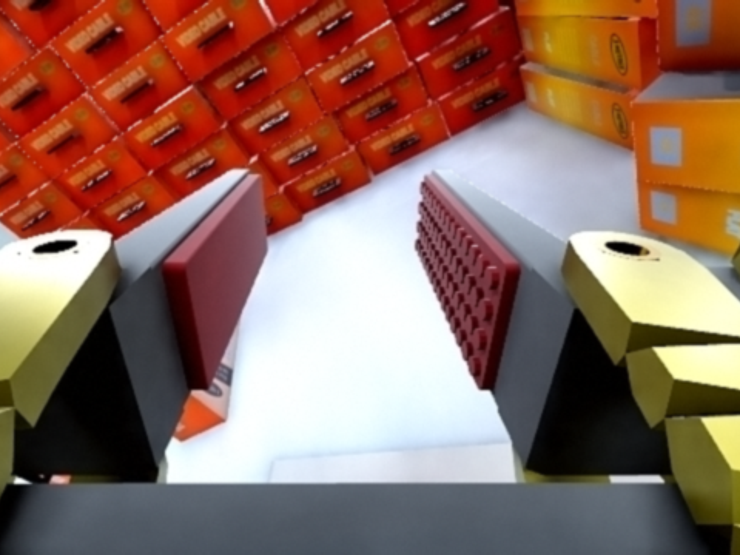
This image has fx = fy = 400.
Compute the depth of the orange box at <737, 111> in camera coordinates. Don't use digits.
seventeen centimetres

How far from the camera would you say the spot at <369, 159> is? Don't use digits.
forty-eight centimetres

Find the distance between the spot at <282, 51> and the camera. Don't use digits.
thirty-nine centimetres

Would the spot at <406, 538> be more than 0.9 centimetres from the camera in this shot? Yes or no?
yes

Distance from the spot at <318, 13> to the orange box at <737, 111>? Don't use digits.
thirty-four centimetres

